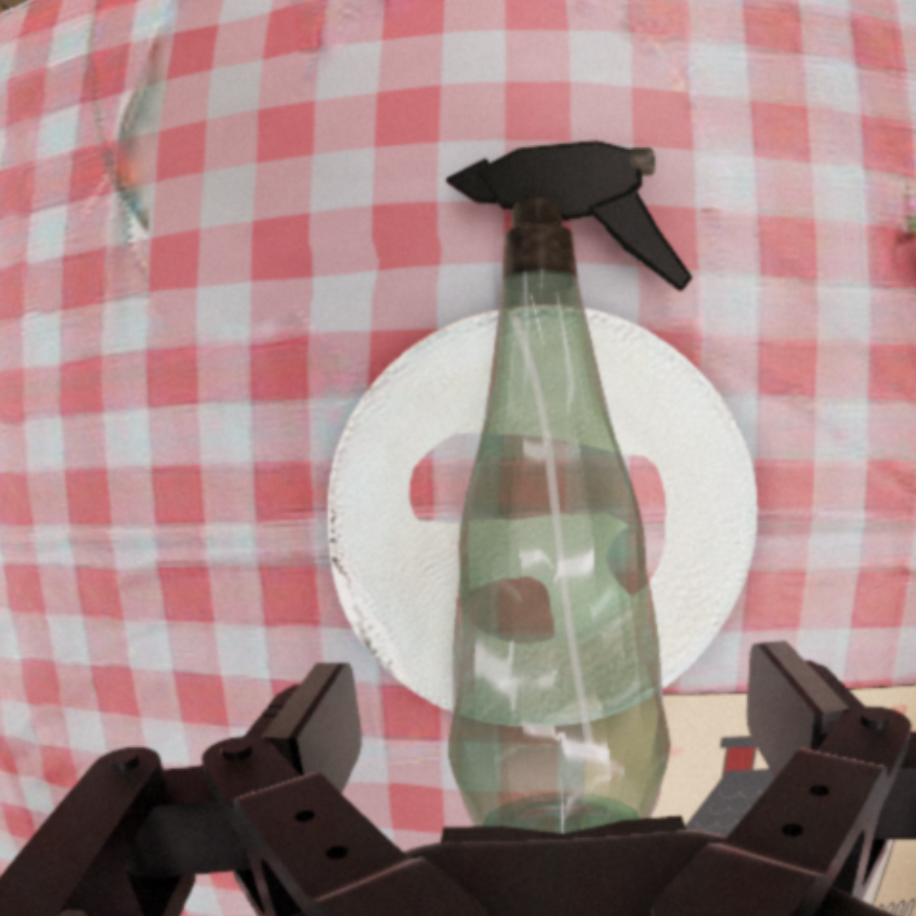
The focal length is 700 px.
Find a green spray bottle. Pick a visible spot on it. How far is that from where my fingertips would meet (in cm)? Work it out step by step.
Where the fingertips would meet: pixel (553, 687), depth: about 14.9 cm
Green spray bottle: pixel (566, 650), depth: about 24.6 cm
Ahead = object depth - fingertip depth = 24.6 - 14.9 = 9.7 cm
Right of the fingertips: about 0.9 cm
Down from the fingertips: about 1.3 cm
Straight-line distance = sqrt(ahead^2 + right^2 + down^2) = sqrt(9.7^2 + 0.9^2 + 1.3^2) = 9.8 cm
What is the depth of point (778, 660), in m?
0.13
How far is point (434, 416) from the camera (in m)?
0.32
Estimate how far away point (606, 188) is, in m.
0.28
